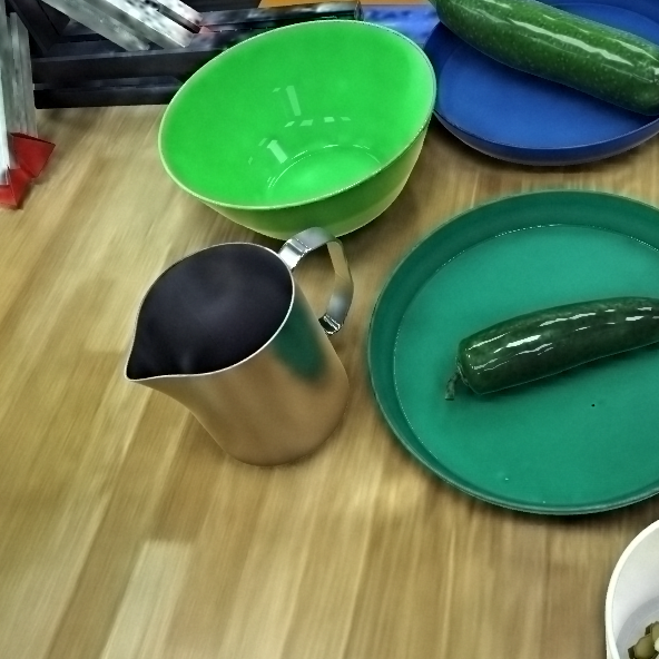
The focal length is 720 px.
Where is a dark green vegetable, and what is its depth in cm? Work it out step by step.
Location: (586, 330)
Opposite edges: (548, 308), (566, 369)
Size in the image = √((566 - 548)² + (369 - 308)²) = 64 px
True size ≈ 3.0 cm
Distance = focal length · true size / size in the image = 720 · 3.0 / 64 = 33.8 cm
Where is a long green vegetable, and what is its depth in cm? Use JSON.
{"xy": [587, 48], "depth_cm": 43.2}
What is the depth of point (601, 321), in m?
0.337
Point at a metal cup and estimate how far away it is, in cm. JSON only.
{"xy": [247, 370], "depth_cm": 29.0}
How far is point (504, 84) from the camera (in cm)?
48.5
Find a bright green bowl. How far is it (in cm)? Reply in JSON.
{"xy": [242, 126], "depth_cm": 45.6}
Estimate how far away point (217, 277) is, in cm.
34.0
